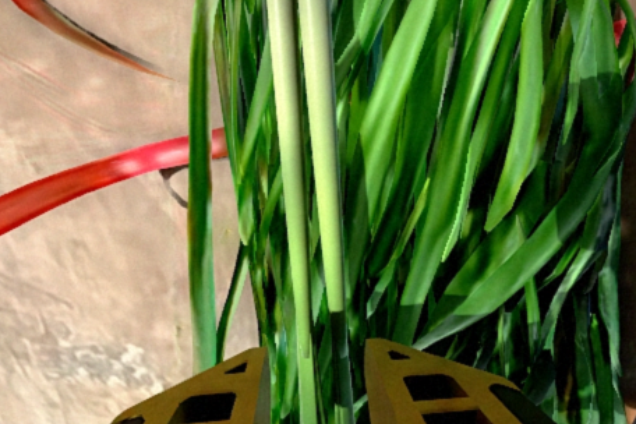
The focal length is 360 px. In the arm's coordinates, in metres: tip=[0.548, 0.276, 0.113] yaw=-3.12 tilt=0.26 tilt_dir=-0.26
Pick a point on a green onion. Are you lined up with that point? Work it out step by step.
Green onion: pixel (328, 215)
Going straight down, the gripper lands at: (333, 292)
Error right in the picture ≈ 0.001 m
Error up in the picture ≈ 0.035 m
Picture right, in the arm's axes = (cos(yaw), sin(yaw)) = (cos(-3.12), sin(-3.12)) = (-1.000, -0.022)
Picture up, in the arm's axes = (-sin(yaw), cos(yaw)) = (0.022, -1.000)
Move = error right · picture right + error up · picture up = 0.001 · (-1.000, -0.022) + 0.035 · (0.022, -1.000) = (0.000, -0.035) m
Target = tip + move = (0.548, 0.276) + (0.000, -0.035) = (0.548, 0.241) m
Length of the move = √(0.000² + (-0.035)²) = 0.035 m
Lined up (within 0.02 m)? 0.035 ≥ 0.02, so no
